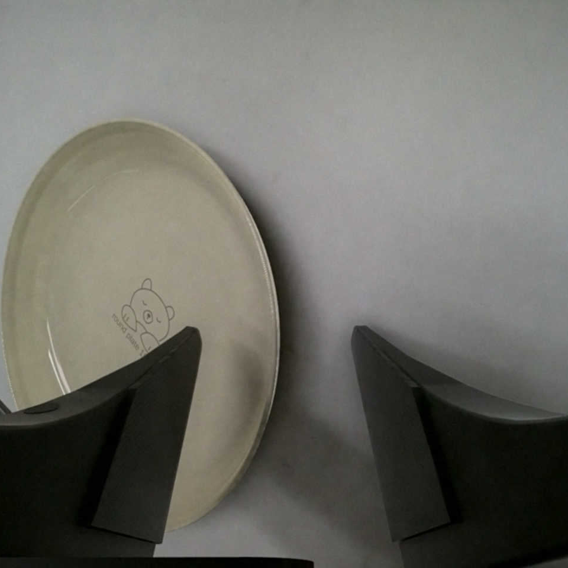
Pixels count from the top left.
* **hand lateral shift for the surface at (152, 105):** 0.070 m left
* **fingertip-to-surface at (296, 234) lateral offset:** 0.008 m right
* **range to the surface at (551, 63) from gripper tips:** 0.124 m
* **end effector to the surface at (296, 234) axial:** 0.044 m
